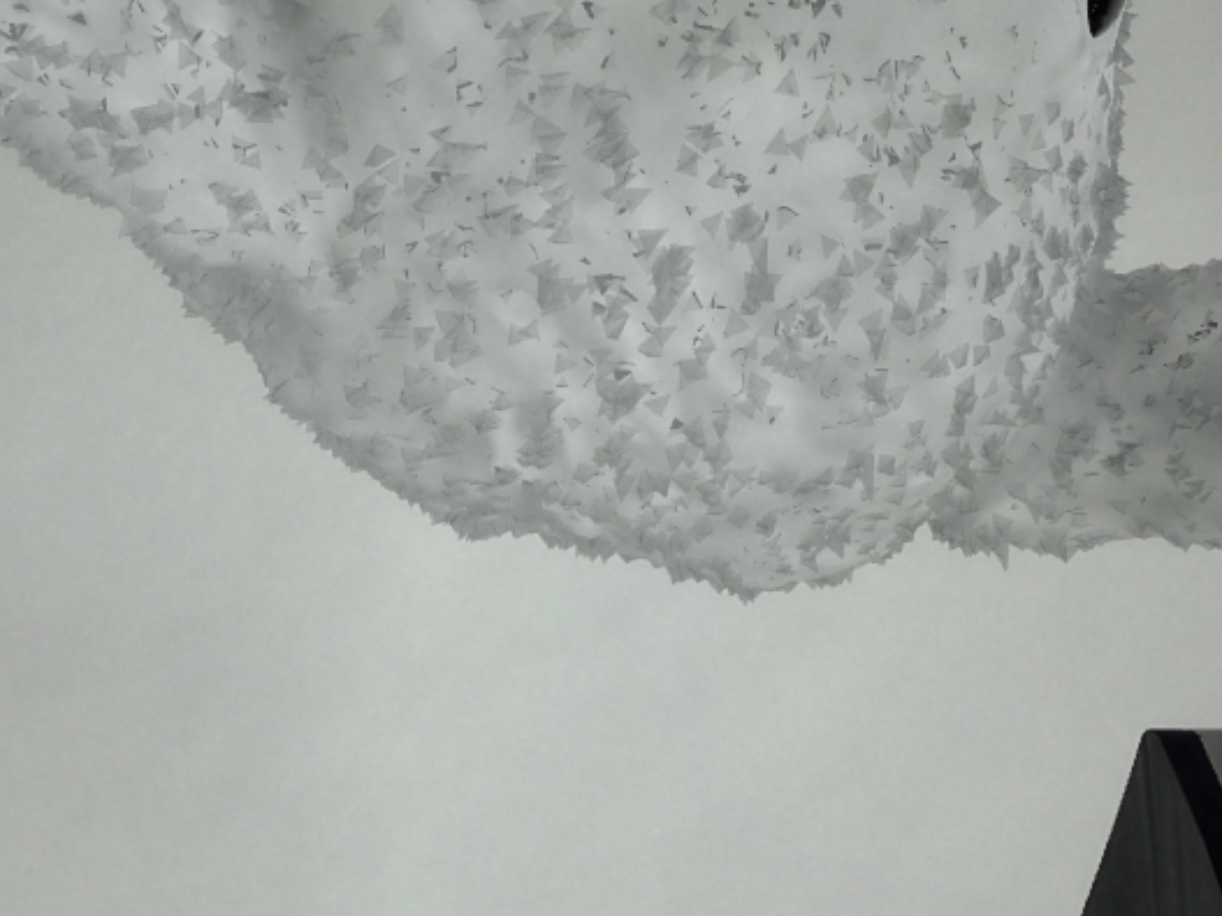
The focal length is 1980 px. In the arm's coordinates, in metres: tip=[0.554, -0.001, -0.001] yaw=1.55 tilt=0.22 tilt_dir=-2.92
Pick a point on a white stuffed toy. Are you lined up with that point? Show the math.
White stuffed toy: at (780, 147)
Spot straight below the gripper: (531, 363)
Offset right in the picture ≈ 0.021 m
Offset up in the picture ≈ 0.021 m
Picture right, in the arm's axes = (cos(yaw), sin(yaw)) = (cos(1.55), sin(1.55)) = (0.021, 1.000)
Picture up, in the arm's axes = (-sin(yaw), cos(yaw)) = (-1.000, 0.021)
Move = offset right × picture right + offset up × picture up = 0.021 × (0.021, 1.000) + 0.021 × (-1.000, 0.021) = (-0.021, 0.021) m
New position = tip + move = (0.554, -0.001) + (-0.021, 0.021) = (0.533, 0.020) m
Length of the move = √((-0.021)² + 0.021²) = 0.030 m
Lined up (within 0.02 m)? 0.030 ≥ 0.02, so no
